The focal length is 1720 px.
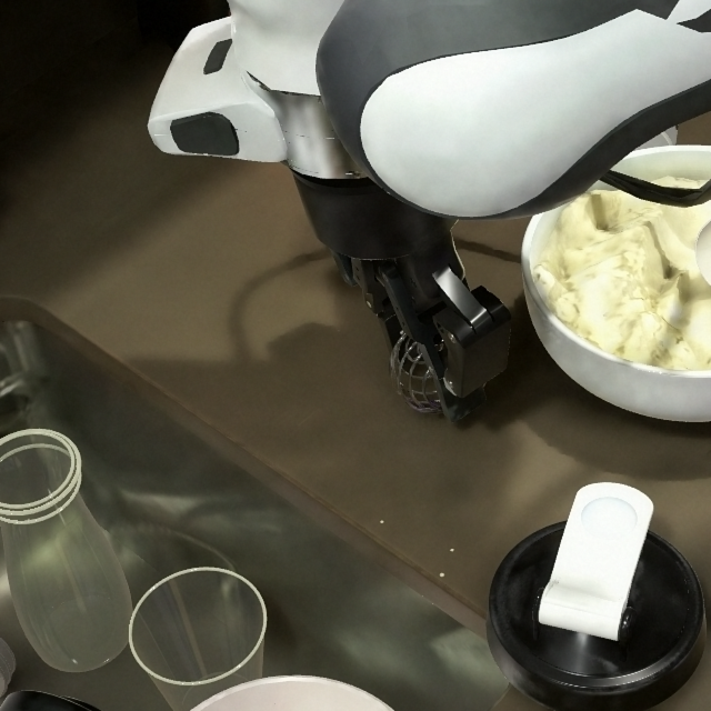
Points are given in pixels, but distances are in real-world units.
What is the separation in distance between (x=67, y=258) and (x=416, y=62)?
482 millimetres

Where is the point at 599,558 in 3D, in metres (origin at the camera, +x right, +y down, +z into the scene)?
(0.105, 0.087, 0.741)

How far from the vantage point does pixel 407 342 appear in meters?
0.87

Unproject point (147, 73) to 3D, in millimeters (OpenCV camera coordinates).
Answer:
(-133, -180, 1097)

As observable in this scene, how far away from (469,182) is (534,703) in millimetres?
284

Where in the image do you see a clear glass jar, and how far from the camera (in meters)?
[43,526], 0.924 meters

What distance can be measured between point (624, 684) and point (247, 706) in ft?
0.81

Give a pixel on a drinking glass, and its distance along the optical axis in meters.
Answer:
(218,640), 0.985 meters

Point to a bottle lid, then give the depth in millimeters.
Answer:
[604,600], 724 millimeters

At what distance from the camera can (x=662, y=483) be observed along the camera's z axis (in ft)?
2.71

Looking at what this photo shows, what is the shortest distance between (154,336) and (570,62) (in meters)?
0.45

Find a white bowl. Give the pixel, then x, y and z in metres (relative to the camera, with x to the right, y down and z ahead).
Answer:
(663, 389), at (0.142, 0.016, 0.791)

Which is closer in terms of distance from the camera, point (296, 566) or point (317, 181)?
point (317, 181)

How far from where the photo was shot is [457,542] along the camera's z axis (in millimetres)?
814

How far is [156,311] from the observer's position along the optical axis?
944 mm

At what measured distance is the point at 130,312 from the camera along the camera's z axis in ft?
3.10

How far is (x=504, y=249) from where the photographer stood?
3.122 feet

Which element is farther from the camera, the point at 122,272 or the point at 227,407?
the point at 122,272

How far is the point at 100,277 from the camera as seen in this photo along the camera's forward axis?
3.176ft

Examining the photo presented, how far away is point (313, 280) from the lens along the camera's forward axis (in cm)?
94.9

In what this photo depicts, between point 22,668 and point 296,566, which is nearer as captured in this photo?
point 296,566
